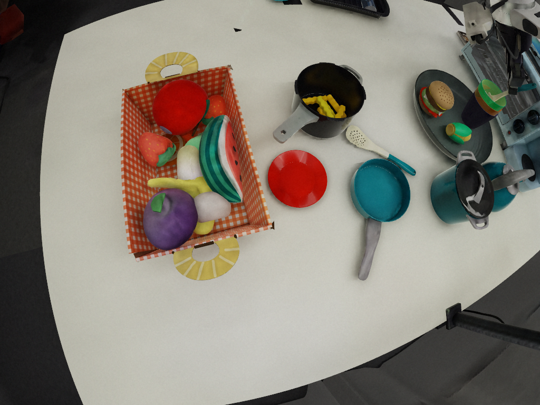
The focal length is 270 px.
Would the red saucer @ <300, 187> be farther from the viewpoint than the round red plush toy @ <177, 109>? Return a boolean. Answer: True
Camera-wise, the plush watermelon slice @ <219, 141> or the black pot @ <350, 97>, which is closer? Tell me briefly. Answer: The plush watermelon slice is closer.
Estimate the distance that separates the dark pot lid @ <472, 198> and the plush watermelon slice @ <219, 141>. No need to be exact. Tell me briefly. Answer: About 43 centimeters apart.
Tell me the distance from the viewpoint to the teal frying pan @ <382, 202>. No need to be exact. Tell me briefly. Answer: Close to 45 centimeters.
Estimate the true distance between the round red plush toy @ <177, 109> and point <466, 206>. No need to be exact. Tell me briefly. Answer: Somewhere around 48 centimeters.
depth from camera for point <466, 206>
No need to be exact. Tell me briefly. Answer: 37 centimeters, roughly.
